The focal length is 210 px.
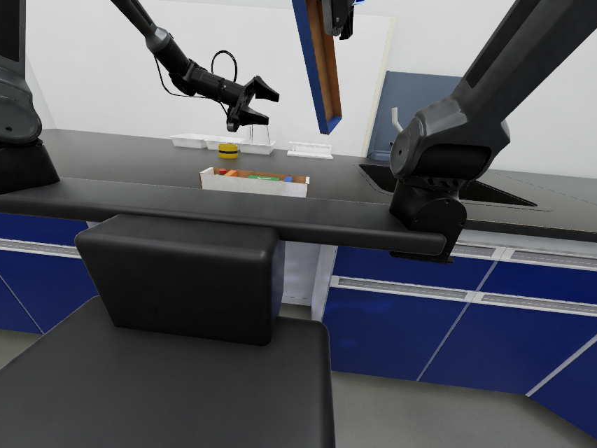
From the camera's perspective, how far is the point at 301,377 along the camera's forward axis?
237 mm

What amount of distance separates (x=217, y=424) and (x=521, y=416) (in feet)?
4.68

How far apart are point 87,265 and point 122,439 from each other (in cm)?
17.2

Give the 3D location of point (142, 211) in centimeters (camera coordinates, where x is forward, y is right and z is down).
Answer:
(26.4, -20.2, -1.7)

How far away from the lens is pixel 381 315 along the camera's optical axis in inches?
28.84

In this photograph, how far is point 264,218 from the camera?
0.864ft

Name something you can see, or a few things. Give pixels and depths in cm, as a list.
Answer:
- white test tube rack (319,154): 114.9 cm

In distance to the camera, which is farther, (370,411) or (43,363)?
(370,411)

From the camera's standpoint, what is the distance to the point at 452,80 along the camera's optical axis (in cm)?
105.1

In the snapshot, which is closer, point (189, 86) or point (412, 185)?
point (412, 185)

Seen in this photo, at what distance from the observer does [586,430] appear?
2.638ft

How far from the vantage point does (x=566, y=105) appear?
1088mm

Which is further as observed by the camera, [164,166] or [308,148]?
[308,148]

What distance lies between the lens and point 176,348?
0.26 meters

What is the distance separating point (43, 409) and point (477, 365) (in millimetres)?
1191

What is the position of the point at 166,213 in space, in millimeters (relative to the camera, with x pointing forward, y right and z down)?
(263, -169, -14)

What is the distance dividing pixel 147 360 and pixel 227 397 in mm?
108

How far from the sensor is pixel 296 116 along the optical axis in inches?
45.90
